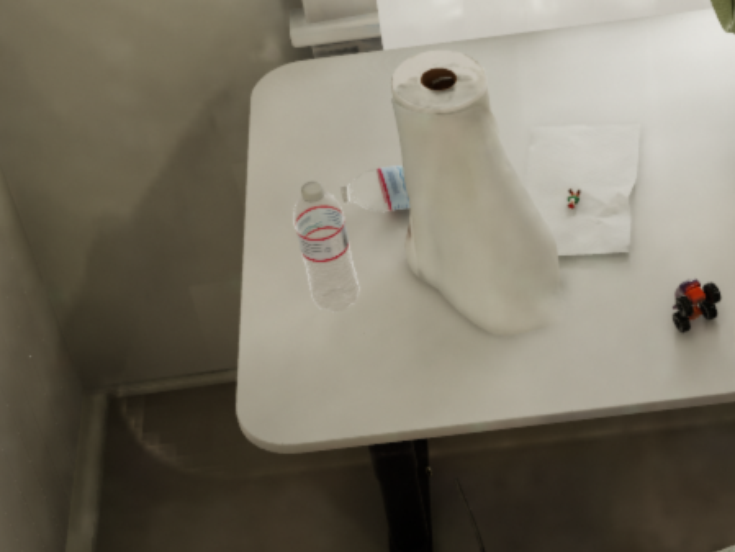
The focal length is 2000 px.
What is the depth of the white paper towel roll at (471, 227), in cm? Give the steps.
True size ≈ 37.4 cm
Edges: (402, 62), (516, 334)
Size in the image = sqrt((516 - 402)^2 + (334 - 62)^2) = 295 px
Distance = focal length * true size / size in the image = 2000 * 37.4 / 295 = 253.6 cm
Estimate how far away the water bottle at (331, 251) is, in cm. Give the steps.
True size ≈ 6.2 cm
Edges: (302, 258), (350, 247)
Size in the image = sqrt((350 - 302)^2 + (258 - 247)^2) = 49 px
Distance = focal length * true size / size in the image = 2000 * 6.2 / 49 = 253.1 cm
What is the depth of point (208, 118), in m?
3.22
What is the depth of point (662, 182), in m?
2.74
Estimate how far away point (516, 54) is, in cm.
298.5
